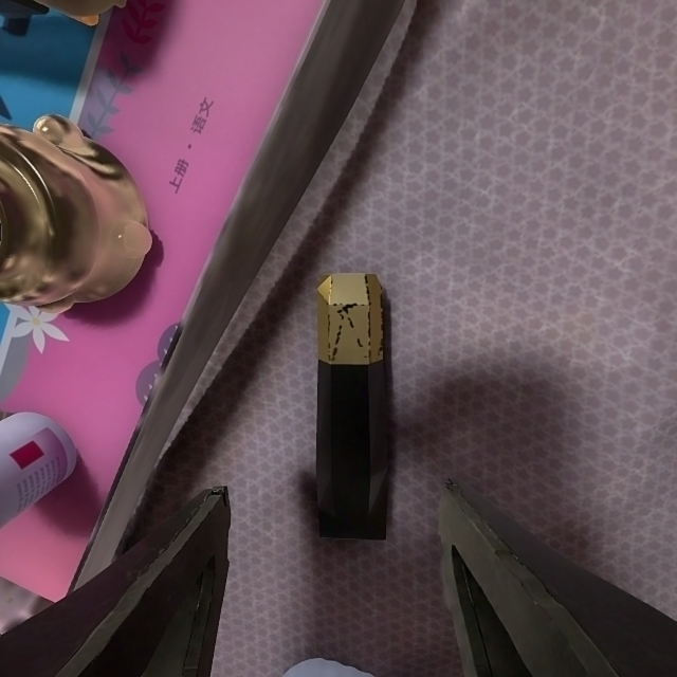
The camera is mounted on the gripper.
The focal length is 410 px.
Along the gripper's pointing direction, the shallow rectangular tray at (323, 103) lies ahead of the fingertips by three centimetres.
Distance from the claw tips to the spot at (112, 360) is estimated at eight centimetres.
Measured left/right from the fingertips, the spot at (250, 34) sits two centimetres left.
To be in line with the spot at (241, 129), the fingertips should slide two centimetres left.
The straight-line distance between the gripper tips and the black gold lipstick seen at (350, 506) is four centimetres.
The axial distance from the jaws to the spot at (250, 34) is five centimetres.
